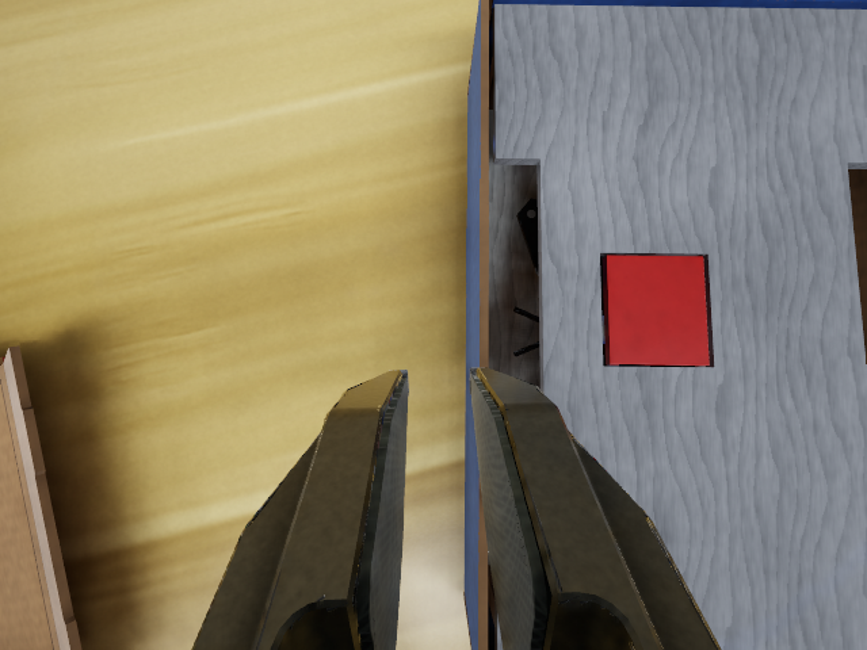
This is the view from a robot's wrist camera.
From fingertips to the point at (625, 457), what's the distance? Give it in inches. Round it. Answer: 3in
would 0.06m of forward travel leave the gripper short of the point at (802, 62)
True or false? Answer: true
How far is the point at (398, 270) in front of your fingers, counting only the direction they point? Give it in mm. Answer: 103mm
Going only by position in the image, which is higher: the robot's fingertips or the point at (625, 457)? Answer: the robot's fingertips
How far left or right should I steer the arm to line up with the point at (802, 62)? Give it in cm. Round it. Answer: 11cm to the right
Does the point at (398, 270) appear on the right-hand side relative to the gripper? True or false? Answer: false
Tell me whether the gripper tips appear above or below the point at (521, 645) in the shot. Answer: above
